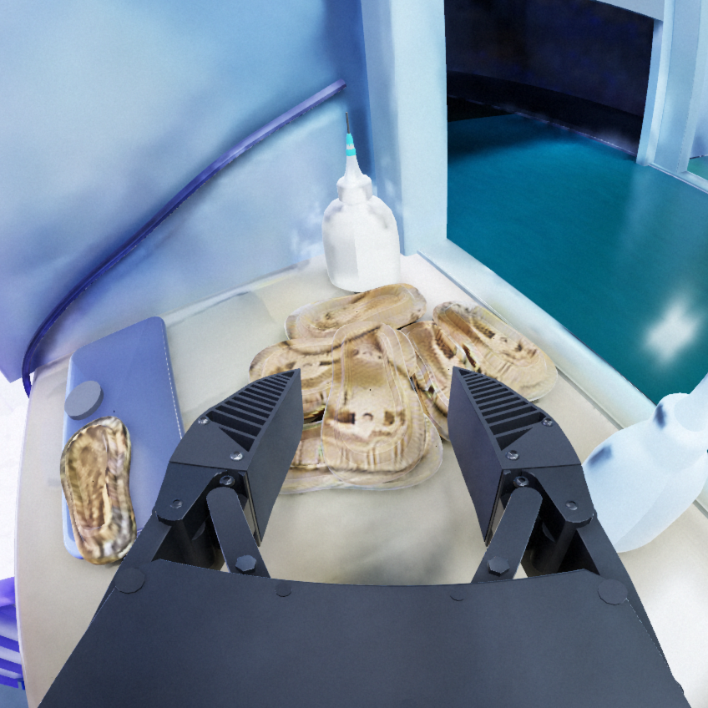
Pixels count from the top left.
- Is the sole seen at (377, 395) more than 60 mm wide, edge to edge?
- no
- which is nearer, the sandal sole seen at (103, 440) or the white glue bottle seen at (366, 225)
- the sandal sole
